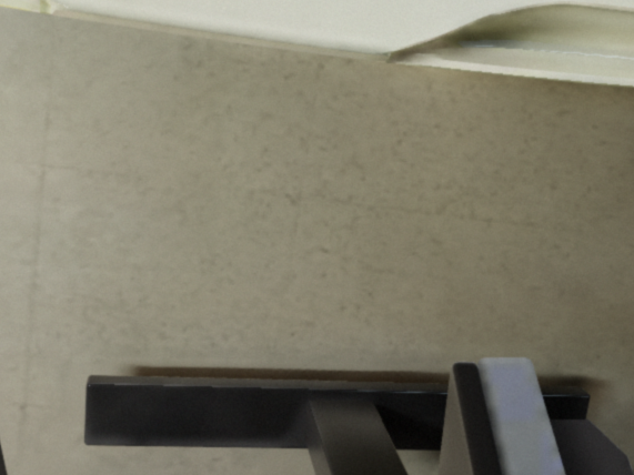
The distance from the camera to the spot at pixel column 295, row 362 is 121 centimeters.
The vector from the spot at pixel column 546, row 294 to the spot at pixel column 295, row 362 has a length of 34 centimeters.
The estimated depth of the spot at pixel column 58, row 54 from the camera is 108 centimeters.
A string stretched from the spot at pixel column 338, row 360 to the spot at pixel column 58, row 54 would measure 51 centimeters.
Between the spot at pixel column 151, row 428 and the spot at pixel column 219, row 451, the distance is 16 centimeters.
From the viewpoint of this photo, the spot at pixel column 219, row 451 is 122 centimeters away.
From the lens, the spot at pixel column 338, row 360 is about 122 centimeters away.
